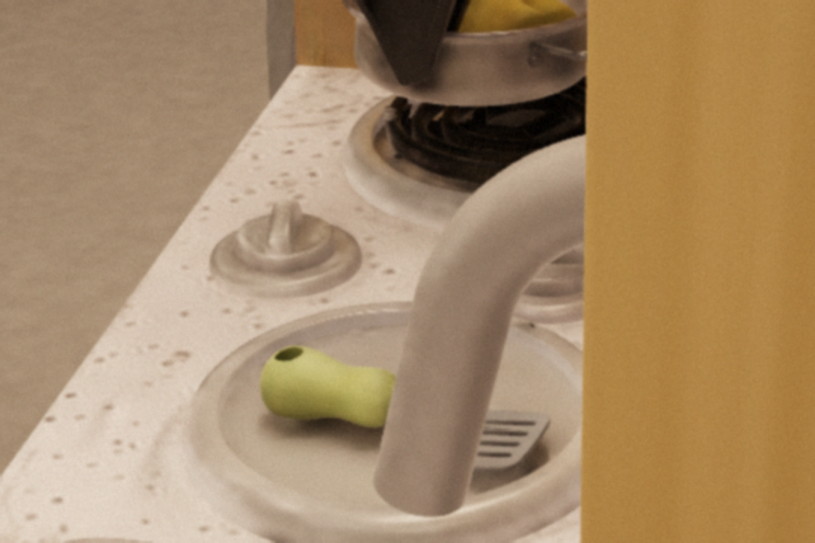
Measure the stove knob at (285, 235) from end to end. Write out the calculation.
Physical span: about 3.5 cm
Opposite edges: (235, 235), (334, 235)
Span in pixels = 334 - 235 = 99 px
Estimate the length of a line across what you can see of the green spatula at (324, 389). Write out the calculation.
Physical span: about 1.9 cm
Opposite edges: (319, 417), (332, 357)
Span in pixels = sqrt((332 - 319)^2 + (417 - 357)^2) = 61 px
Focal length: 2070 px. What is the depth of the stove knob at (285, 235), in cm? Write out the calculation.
Depth = focal length * physical span / span in pixels = 2070 * 3.5 / 99 = 73.2 cm
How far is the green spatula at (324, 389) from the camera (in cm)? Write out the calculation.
Depth = focal length * physical span / span in pixels = 2070 * 1.9 / 61 = 64.5 cm
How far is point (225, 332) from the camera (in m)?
0.697
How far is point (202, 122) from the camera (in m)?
2.359
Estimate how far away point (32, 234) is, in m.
2.117
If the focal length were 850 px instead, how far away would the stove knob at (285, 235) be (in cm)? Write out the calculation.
Depth = focal length * physical span / span in pixels = 850 * 3.5 / 99 = 30.1 cm
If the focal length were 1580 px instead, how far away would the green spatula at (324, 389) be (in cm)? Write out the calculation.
Depth = focal length * physical span / span in pixels = 1580 * 1.9 / 61 = 49.2 cm
